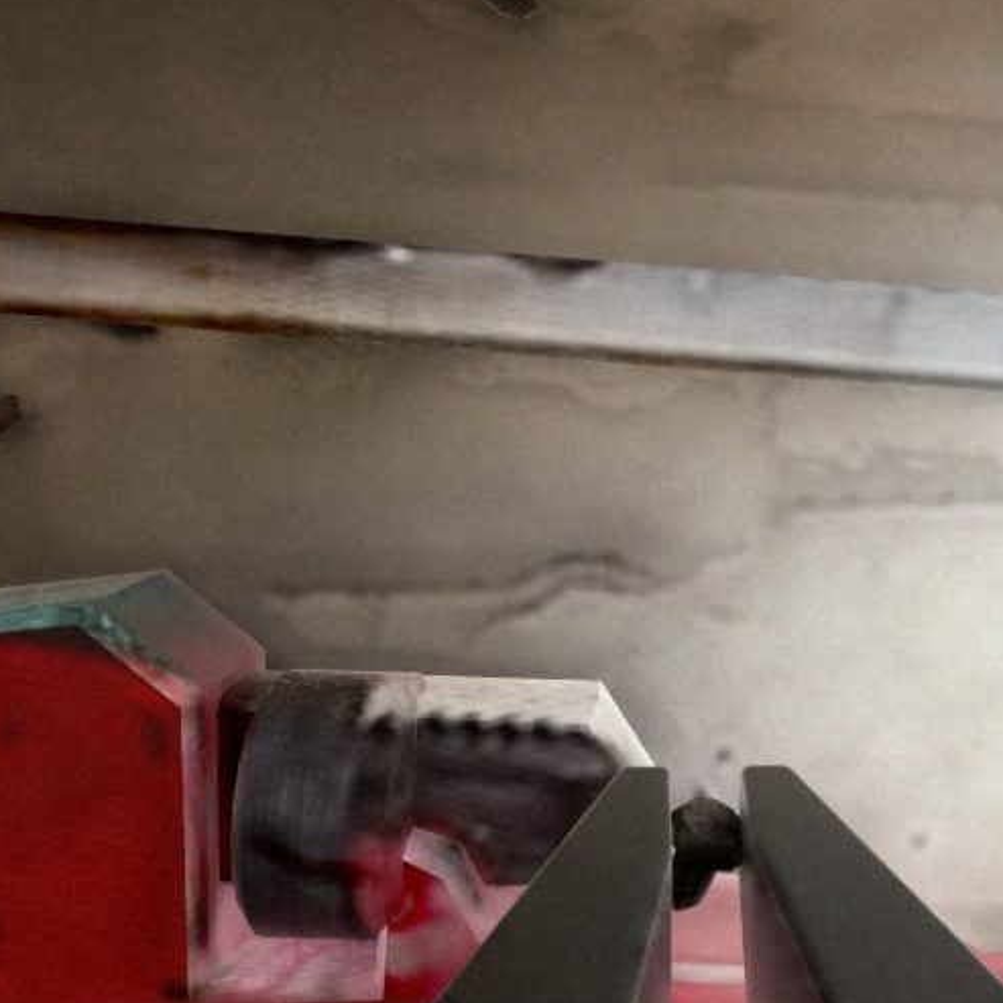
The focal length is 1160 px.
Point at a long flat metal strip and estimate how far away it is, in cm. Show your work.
Location: (829, 314)
Opposite edges: (657, 365), (665, 266)
Size in pixels = √((665 - 657)² + (365 - 266)²) = 99 px
Real size ≈ 1.2 cm
Distance = focal length · real size / size in pixels = 1160 · 1.2 / 99 = 14.1 cm
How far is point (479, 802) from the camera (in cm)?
12.6
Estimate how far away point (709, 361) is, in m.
0.142
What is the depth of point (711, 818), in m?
0.096
